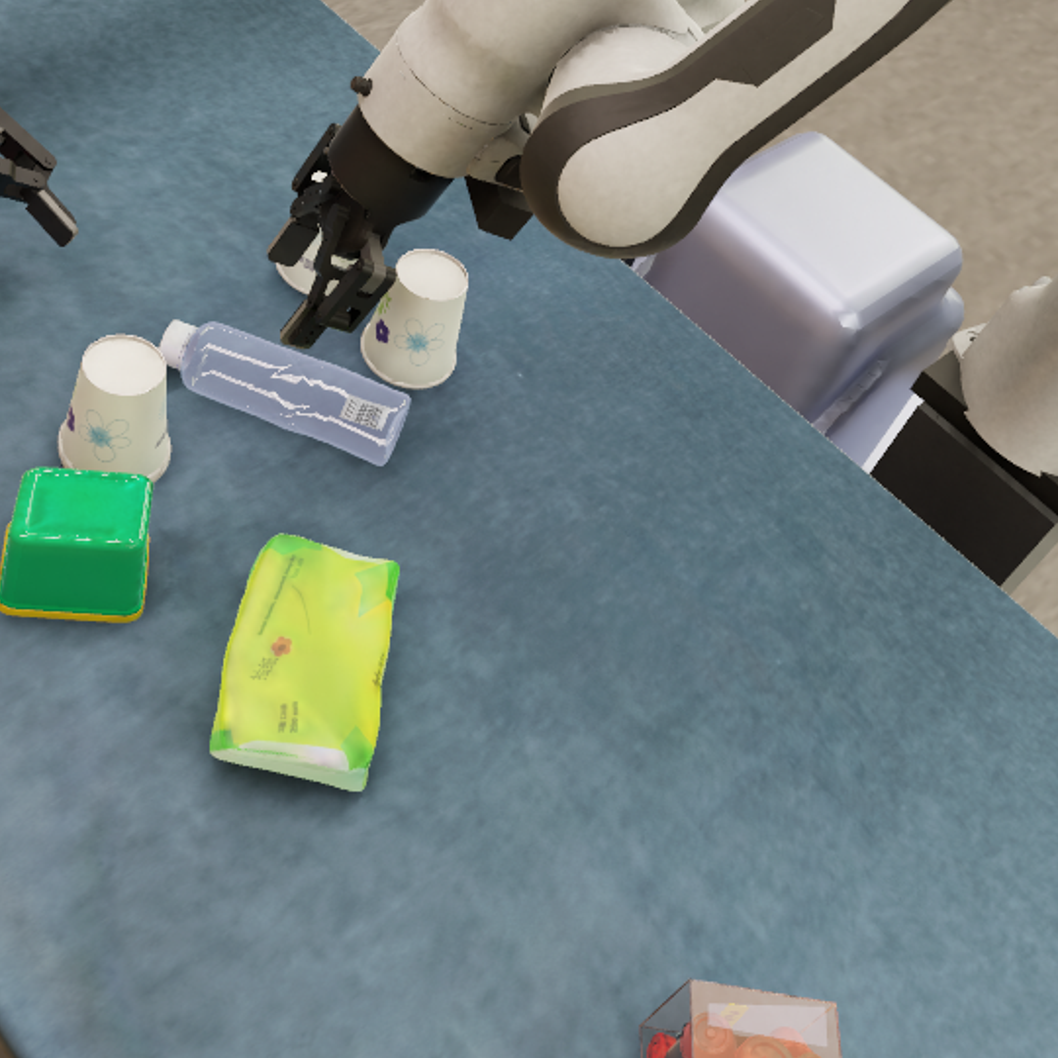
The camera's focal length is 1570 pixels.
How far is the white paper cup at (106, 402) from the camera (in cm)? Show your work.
Real size ≈ 6.1 cm
Edge pixels: (72, 398), (166, 410)
Apparent size = √((166 - 72)² + (410 - 398)²) = 95 px
Depth = focal length · real size / apparent size = 1570 · 6.1 / 95 = 100.8 cm
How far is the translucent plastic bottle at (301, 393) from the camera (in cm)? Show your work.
Real size ≈ 16.0 cm
Edge pixels: (186, 348), (399, 432)
Apparent size = √((399 - 186)² + (432 - 348)²) = 229 px
Depth = focal length · real size / apparent size = 1570 · 16.0 / 229 = 109.7 cm
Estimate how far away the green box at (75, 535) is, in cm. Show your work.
Real size ≈ 9.0 cm
Edge pixels: (69, 613), (81, 470)
Apparent size = √((81 - 69)² + (613 - 470)²) = 144 px
Depth = focal length · real size / apparent size = 1570 · 9.0 / 144 = 98.1 cm
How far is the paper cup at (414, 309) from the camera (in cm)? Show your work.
Real size ≈ 10.5 cm
Edge pixels: (402, 387), (424, 249)
Apparent size = √((424 - 402)² + (387 - 249)²) = 140 px
Depth = focal length · real size / apparent size = 1570 · 10.5 / 140 = 117.8 cm
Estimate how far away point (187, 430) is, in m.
1.102
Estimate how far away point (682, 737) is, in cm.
102.3
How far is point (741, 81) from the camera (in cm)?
78.1
